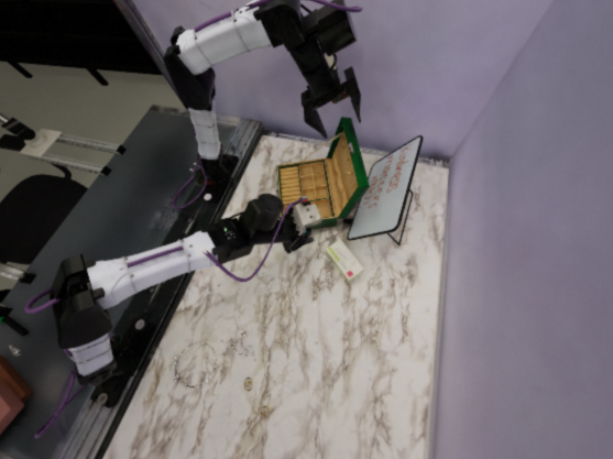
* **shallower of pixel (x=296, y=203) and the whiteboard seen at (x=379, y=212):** pixel (x=296, y=203)
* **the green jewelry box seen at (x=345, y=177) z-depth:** 0.684 m
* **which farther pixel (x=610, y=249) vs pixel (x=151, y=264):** pixel (x=151, y=264)
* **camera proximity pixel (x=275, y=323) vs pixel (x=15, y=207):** pixel (x=275, y=323)
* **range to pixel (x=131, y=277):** 0.380 m
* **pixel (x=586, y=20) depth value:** 0.328 m
